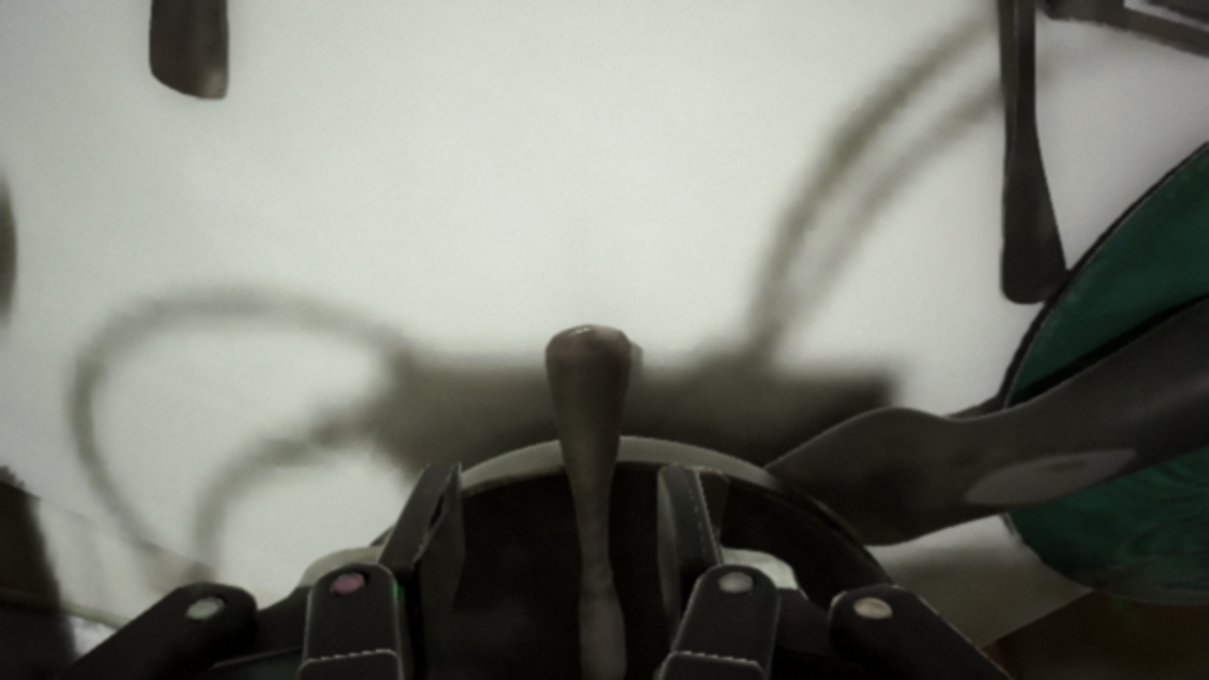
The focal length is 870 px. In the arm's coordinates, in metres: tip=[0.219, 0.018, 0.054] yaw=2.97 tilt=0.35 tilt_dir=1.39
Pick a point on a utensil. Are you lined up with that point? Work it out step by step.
Utensil: pixel (575, 391)
Where the gripper would land: (571, 360)
Error right in the picture ≈ 0.001 m
Error up in the picture ≈ -0.011 m
Picture right, in the arm's axes = (cos(yaw), sin(yaw)) = (cos(2.97), sin(2.97)) = (-0.985, 0.171)
Picture up, in the arm's axes = (-sin(yaw), cos(yaw)) = (-0.171, -0.985)
Move = error right × picture right + error up × picture up = 0.001 × (-0.985, 0.171) + (-0.011) × (-0.171, -0.985) = (0.001, 0.011) m
Goal = tip + move = (0.219, 0.018) + (0.001, 0.011) = (0.220, 0.029) m
Distance to move = √(0.001² + 0.011²) = 0.011 m
Lined up (within 0.02 m)? 0.011 < 0.02, so yes
